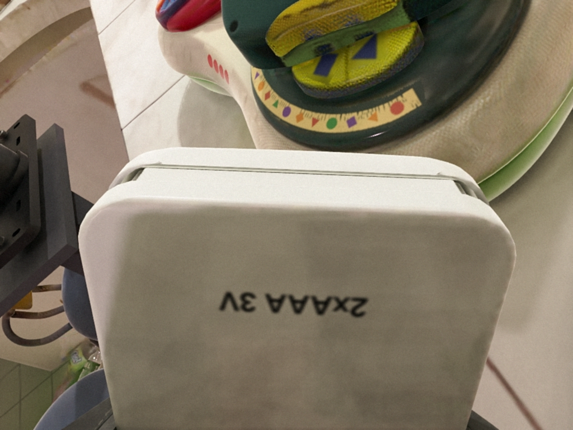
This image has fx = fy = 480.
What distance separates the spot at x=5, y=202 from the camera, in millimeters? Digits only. 451
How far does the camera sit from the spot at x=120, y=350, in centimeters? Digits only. 6.7
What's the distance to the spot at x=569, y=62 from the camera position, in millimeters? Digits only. 204
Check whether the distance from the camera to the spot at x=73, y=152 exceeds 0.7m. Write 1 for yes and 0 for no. 1
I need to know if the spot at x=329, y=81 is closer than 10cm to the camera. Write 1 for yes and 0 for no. 0
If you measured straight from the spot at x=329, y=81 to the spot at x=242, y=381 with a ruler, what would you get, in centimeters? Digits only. 17.4
